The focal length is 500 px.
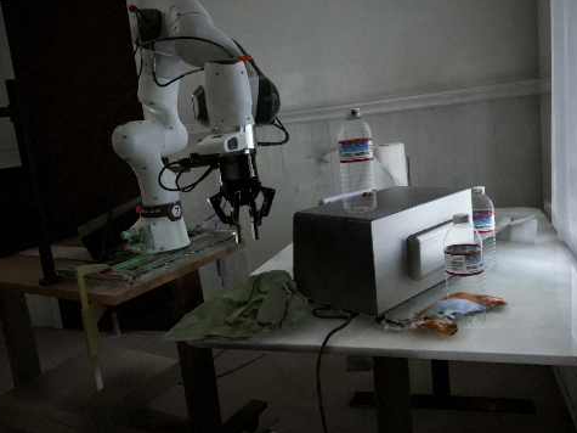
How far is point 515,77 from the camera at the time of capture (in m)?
2.15

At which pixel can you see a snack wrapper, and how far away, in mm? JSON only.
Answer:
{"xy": [405, 327], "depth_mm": 887}

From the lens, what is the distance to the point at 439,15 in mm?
2198

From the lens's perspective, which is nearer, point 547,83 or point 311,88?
point 547,83

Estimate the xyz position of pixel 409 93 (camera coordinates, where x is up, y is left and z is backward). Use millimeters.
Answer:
(569, -560, -2304)

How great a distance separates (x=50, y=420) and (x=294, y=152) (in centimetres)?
155.9

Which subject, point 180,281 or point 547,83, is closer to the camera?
point 180,281

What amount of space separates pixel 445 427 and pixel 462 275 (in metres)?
1.19

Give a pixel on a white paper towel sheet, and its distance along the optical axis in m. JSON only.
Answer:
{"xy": [516, 232], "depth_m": 1.342}

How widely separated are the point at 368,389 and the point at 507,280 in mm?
1201

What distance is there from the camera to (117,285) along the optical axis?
1.34 m

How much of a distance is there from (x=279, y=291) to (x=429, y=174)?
1.56m

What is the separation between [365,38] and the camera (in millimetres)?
2321

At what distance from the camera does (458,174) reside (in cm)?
230.6

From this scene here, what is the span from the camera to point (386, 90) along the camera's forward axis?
2336 mm

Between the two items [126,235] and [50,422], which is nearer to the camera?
[126,235]

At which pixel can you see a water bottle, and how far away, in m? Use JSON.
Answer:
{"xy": [458, 263], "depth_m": 0.849}

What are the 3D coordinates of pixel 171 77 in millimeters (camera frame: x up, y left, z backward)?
(388, 325, -1396)

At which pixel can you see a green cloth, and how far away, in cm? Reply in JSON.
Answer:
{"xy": [252, 313], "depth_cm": 97.6}

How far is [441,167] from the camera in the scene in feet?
7.62

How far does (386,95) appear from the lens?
234.0 centimetres
